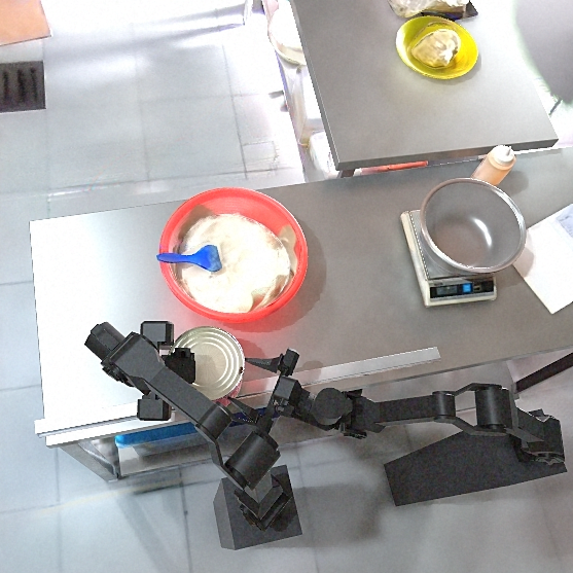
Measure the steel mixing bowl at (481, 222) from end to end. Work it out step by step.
True size ≈ 24.2 cm
Edges: (420, 226), (525, 226)
Size in the image = 525 - 420 = 105 px
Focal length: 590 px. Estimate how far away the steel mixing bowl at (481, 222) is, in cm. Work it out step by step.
Depth = focal length · true size / size in the image = 590 · 24.2 / 105 = 136.0 cm
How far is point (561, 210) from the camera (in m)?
1.55
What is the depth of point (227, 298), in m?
1.33
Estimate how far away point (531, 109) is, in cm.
157.2
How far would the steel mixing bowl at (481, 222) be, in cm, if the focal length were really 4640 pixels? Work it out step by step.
Depth = focal length · true size / size in the image = 4640 · 24.2 / 105 = 1069.4 cm
